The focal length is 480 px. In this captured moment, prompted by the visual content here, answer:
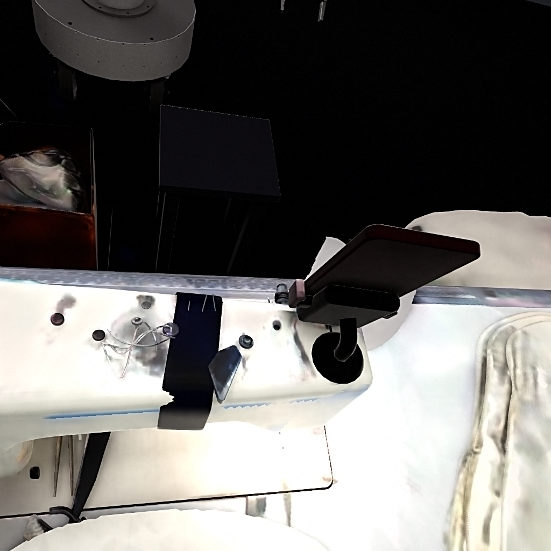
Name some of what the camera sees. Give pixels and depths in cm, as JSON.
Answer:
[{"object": "phone holder", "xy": [366, 307], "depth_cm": 35.8}, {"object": "square stool", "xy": [186, 154], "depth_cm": 120.8}]

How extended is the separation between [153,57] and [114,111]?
310mm

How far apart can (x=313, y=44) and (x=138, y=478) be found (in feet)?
7.786

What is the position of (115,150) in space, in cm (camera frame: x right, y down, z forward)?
(-57.1, -44.4, 172.5)

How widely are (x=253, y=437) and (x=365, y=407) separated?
16.1cm

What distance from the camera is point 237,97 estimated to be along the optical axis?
2058 mm

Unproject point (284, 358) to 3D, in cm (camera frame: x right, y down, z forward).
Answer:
(0.7, 6.9, 40.2)

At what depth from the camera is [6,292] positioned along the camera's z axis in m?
0.368

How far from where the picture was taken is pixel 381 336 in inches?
27.88

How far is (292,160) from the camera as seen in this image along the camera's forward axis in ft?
6.383

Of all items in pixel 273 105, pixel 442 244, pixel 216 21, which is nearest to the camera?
pixel 442 244

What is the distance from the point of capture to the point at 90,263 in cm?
104.1

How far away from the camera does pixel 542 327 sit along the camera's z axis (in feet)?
2.587

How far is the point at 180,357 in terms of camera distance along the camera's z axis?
0.375 meters

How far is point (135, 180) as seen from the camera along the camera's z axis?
1.680 m

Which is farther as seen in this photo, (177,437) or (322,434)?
(322,434)

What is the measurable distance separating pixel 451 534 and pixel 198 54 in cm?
209.7

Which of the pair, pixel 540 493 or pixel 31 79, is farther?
pixel 31 79
